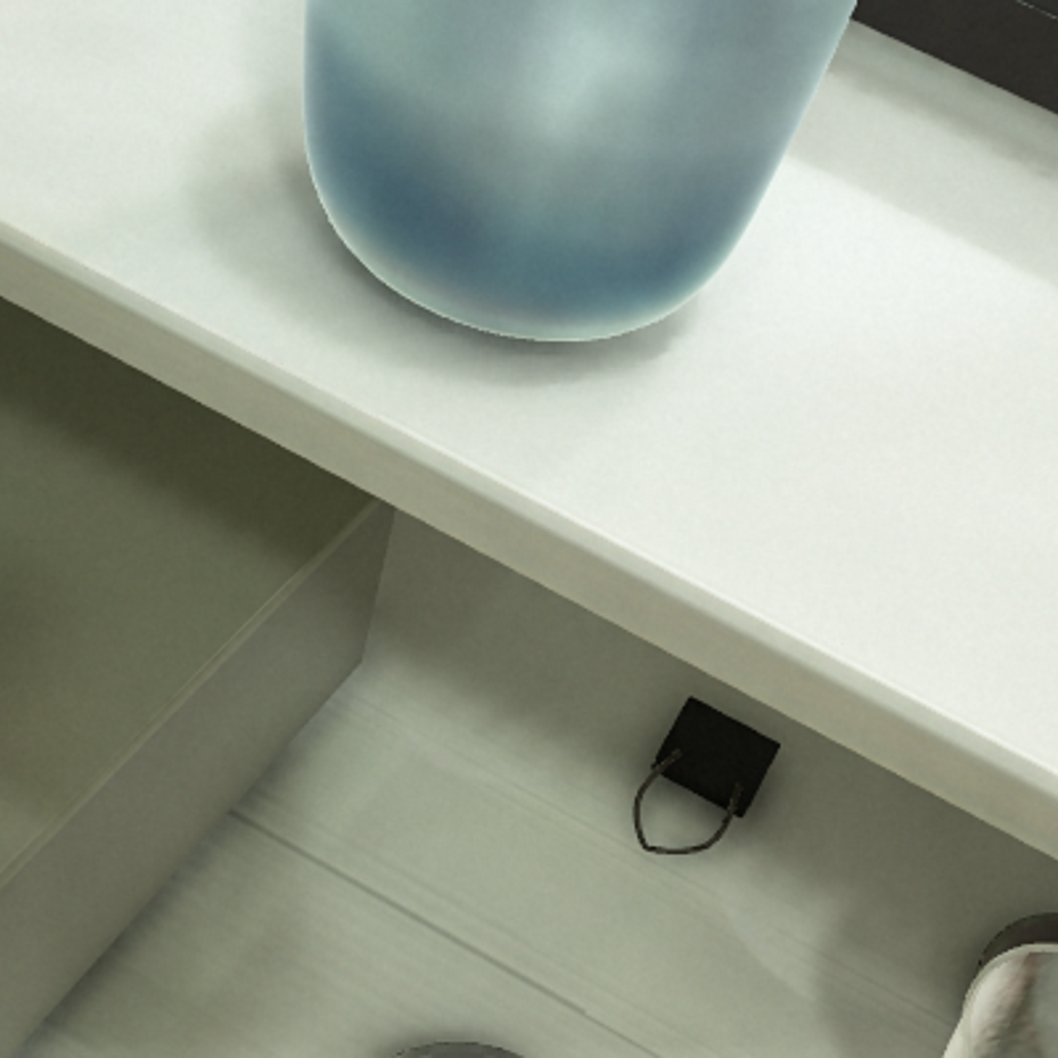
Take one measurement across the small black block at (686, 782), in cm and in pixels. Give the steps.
Actual span ≈ 3.8 cm
Opposite edges: (652, 764), (745, 813)
Span in pixels = sqrt((745 - 652)^2 + (813 - 764)^2) = 105 px
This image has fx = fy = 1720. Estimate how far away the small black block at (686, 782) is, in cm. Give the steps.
Depth = focal length * actual span / span in pixels = 1720 * 3.8 / 105 = 62.2 cm
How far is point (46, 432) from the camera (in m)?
0.52
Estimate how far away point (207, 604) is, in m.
0.49
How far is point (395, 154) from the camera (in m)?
0.29
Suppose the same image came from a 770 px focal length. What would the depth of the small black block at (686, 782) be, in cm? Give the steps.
Depth = focal length * actual span / span in pixels = 770 * 3.8 / 105 = 27.9 cm
